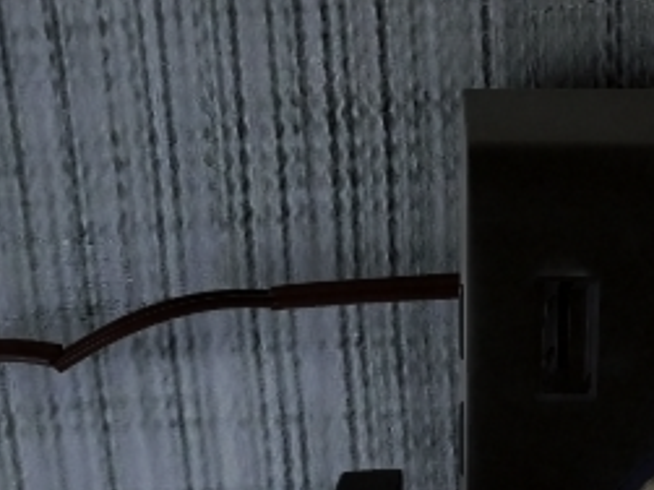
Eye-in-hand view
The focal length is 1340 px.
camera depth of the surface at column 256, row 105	8 in
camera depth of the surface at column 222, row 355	9 in
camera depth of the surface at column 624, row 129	6 in
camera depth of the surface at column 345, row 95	8 in
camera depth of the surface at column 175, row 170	8 in
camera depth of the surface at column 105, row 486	9 in
